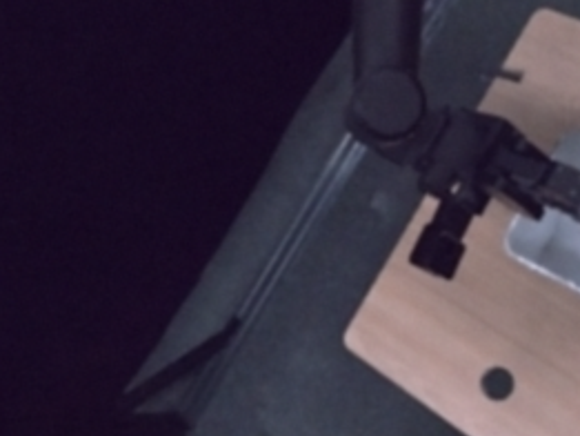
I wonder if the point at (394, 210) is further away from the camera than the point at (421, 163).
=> Yes
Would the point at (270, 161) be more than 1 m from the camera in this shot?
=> Yes
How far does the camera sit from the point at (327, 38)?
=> 1.94 m
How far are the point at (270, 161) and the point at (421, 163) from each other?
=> 1.34 m
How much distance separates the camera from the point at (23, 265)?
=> 1.71 m
